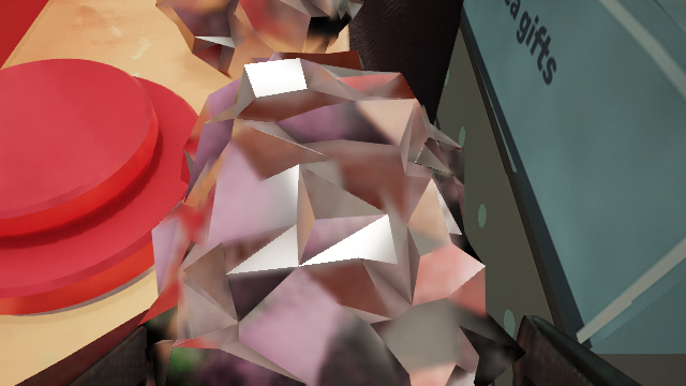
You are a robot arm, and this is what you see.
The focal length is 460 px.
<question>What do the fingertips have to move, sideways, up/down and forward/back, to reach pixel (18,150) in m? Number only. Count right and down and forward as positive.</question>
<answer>[-0.091, -0.024, 0.046]</answer>
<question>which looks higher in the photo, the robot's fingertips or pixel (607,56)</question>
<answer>Pixel (607,56)</answer>
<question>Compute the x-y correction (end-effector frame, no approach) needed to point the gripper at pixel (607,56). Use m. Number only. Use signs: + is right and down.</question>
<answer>[0.120, -0.031]</answer>
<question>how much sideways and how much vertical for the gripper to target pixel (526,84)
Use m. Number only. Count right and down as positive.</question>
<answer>[0.114, 0.000]</answer>
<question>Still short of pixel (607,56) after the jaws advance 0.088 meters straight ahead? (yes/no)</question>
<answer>Yes</answer>
